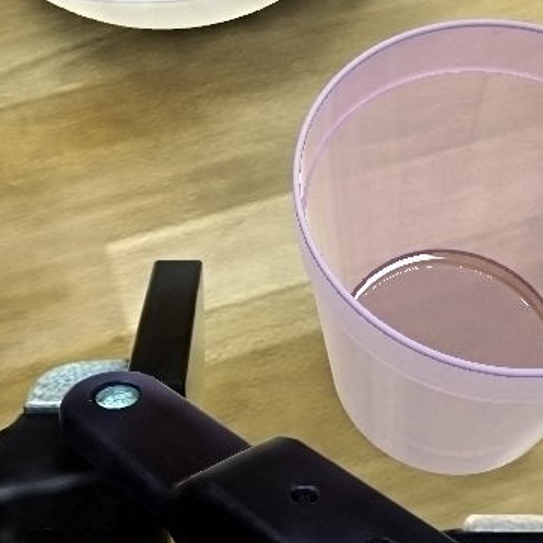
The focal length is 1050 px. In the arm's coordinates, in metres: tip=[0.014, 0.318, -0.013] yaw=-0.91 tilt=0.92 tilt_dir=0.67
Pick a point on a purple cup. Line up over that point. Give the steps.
Purple cup: pixel (462, 263)
Where the gripper would land: (423, 444)
Gap right in the image ≈ 0.014 m
Gap up in the image ≈ 0.045 m
Image right, in the arm's axes = (cos(yaw), sin(yaw)) = (cos(-0.91), sin(-0.91)) = (0.614, -0.790)
Image up, in the arm's axes = (-sin(yaw), cos(yaw)) = (0.790, 0.614)
Move = gap right · image right + gap up · image up = 0.014 · (0.614, -0.790) + 0.045 · (0.790, 0.614) = (0.044, 0.017) m
Target = tip + move = (0.014, 0.318) + (0.044, 0.017) = (0.058, 0.335) m
Length of the move = √(0.044² + 0.017²) = 0.047 m
Lined up to begin with (within 0.02 m)? 0.047 ≥ 0.02, so no
